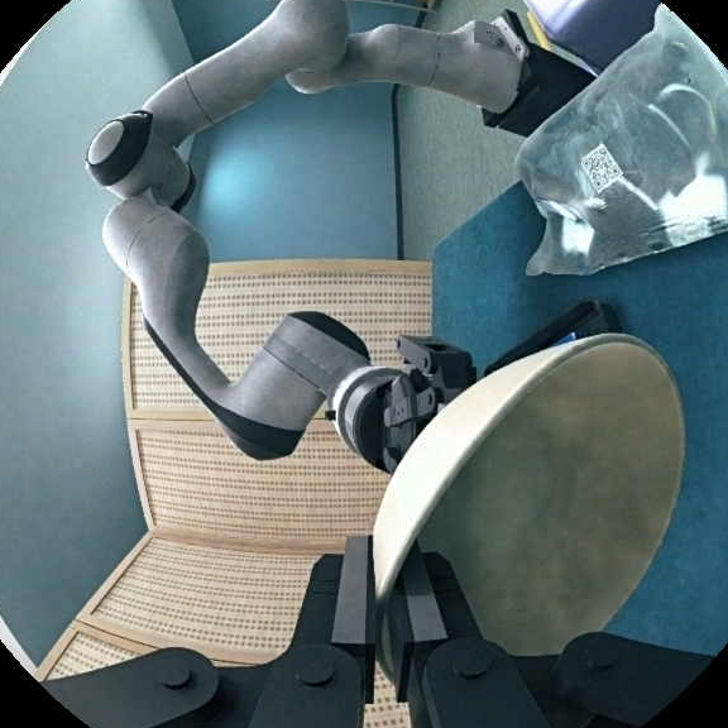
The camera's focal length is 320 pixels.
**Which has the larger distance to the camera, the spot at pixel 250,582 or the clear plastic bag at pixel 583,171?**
The spot at pixel 250,582 is the more distant one.

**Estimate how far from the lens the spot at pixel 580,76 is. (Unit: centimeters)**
31.3 centimeters from the camera.

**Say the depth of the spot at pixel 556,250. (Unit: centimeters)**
32.6 centimeters.

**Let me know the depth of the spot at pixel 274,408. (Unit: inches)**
Roughly 12.3 inches from the viewpoint.

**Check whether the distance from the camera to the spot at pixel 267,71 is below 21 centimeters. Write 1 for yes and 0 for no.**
0

